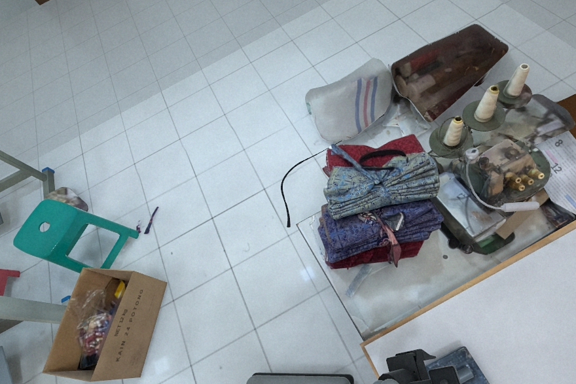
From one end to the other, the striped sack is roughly 0.56 meters.
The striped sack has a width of 0.34 meters.
